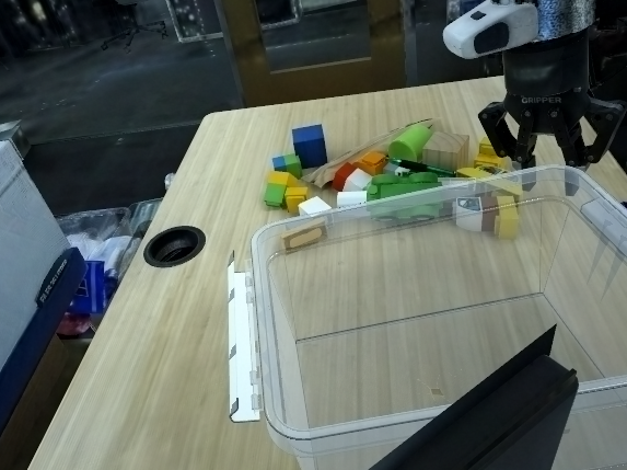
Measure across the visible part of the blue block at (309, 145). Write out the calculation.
Physical size ≈ 6.8 cm
Edge pixels: (306, 127), (313, 167)
Size in pixels = √((313 − 306)² + (167 − 127)²) = 41 px
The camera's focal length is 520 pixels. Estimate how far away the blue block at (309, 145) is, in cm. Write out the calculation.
Distance from the camera = focal length × physical size ÷ size in pixels = 520 × 6.8 ÷ 41 = 86.2 cm
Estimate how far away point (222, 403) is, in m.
0.537
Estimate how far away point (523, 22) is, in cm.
46.5
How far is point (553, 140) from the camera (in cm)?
79.1
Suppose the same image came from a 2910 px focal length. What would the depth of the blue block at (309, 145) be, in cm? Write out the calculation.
Distance from the camera = focal length × physical size ÷ size in pixels = 2910 × 6.8 ÷ 41 = 482.6 cm
